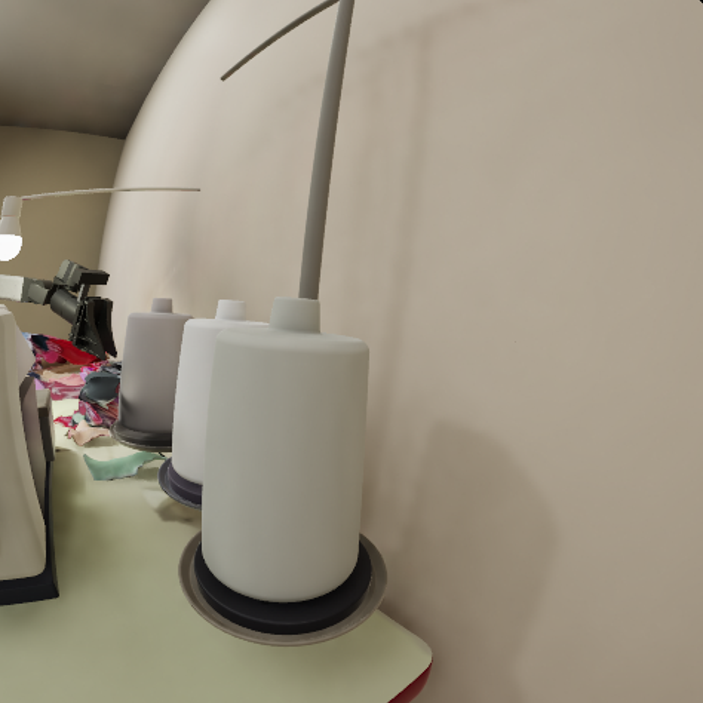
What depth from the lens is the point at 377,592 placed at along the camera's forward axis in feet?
0.63

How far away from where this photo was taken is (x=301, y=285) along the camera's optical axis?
0.28m

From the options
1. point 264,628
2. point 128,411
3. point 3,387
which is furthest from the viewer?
point 128,411

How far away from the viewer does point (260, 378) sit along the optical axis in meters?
0.16

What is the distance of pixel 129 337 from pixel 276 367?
325 mm

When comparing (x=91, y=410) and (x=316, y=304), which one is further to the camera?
(x=91, y=410)

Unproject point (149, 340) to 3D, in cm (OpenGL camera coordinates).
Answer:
(-24.0, 1.7, -37.8)

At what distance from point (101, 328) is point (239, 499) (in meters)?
0.68

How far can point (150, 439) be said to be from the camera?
366 millimetres

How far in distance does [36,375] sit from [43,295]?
0.40 meters

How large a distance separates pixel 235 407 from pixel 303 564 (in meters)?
0.09

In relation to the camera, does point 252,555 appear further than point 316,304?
No

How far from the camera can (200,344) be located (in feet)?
0.94

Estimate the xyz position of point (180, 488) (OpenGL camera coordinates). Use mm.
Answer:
(-156, -122, -281)

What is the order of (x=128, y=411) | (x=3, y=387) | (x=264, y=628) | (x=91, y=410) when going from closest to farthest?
(x=264, y=628), (x=3, y=387), (x=128, y=411), (x=91, y=410)

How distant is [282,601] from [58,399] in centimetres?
87.0

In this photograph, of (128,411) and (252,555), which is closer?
(252,555)

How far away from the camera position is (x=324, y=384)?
165mm

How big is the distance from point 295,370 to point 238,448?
0.158ft

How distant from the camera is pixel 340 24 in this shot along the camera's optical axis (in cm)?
24.5

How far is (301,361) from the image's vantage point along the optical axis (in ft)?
0.53

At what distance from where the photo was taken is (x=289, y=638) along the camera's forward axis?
14.8 centimetres

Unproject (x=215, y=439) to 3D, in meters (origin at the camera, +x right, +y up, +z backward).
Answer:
(-0.070, -0.045, -0.170)
